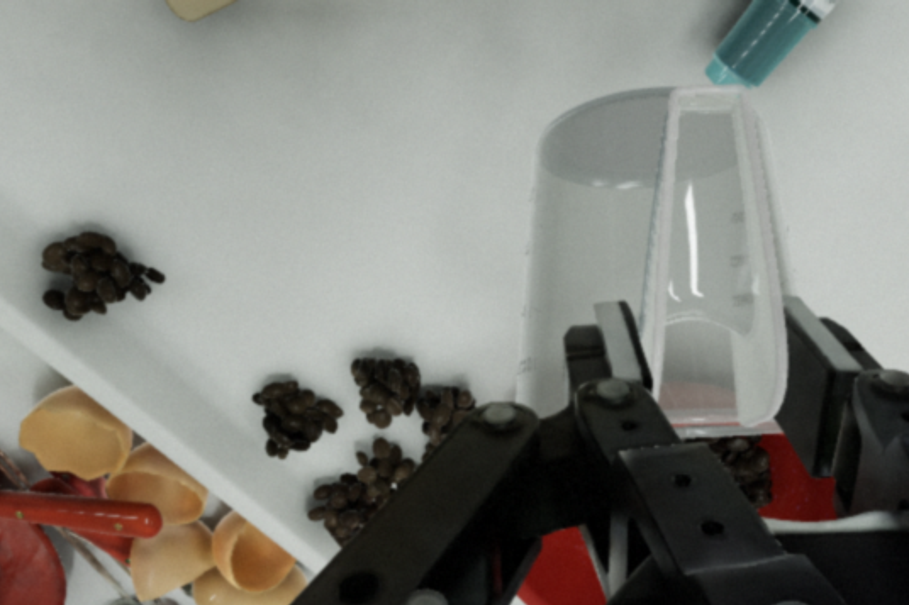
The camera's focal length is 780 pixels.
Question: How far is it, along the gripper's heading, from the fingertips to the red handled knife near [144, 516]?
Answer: 5.0 inches

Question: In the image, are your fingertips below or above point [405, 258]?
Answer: below

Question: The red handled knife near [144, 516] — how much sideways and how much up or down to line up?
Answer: left by 7.9 inches / down by 5.9 inches

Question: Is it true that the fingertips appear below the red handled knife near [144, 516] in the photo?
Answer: no

